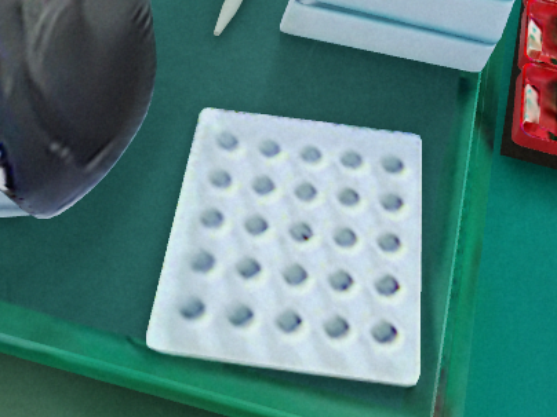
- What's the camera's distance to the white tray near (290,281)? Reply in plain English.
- 44.0 centimeters or so.
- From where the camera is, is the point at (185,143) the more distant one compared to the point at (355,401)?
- yes
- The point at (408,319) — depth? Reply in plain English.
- Depth: 43.3 centimeters.
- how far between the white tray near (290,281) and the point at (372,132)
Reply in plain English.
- 11.6 centimeters or so.
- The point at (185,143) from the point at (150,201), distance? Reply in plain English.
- Best guess: 4.5 centimeters.
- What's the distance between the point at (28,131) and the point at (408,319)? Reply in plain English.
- The distance is about 20.6 centimeters.
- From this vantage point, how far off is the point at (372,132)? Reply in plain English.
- Around 50.6 centimeters.
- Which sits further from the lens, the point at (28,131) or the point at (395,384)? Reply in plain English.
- Farther: the point at (395,384)
